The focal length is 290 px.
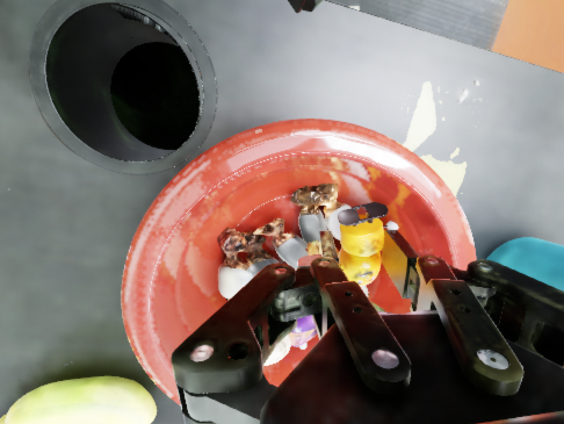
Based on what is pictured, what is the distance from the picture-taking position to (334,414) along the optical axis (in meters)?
0.062

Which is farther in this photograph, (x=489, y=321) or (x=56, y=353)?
(x=56, y=353)

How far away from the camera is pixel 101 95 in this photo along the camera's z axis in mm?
203

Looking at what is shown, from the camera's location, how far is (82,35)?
6.33 inches

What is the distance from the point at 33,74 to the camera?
0.484 feet

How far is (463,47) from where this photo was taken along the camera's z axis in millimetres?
165

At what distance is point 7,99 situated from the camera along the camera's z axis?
0.150 metres

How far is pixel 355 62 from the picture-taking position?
161mm

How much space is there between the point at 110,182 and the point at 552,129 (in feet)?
0.895

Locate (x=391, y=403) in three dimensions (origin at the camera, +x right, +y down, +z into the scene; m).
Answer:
(0.025, 0.043, 0.063)

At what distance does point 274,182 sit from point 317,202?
2.8cm

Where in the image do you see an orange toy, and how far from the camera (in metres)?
[355, 242], 0.157 metres

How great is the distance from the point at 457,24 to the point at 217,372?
1106 millimetres

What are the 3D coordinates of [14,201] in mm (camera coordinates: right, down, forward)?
(-142, -5, 163)

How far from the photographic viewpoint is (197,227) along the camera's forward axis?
5.70 inches

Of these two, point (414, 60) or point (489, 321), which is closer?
point (489, 321)

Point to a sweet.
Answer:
(288, 246)

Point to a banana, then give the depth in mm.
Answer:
(57,412), 171 mm

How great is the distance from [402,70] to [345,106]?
1.46 inches

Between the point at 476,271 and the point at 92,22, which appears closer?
the point at 476,271
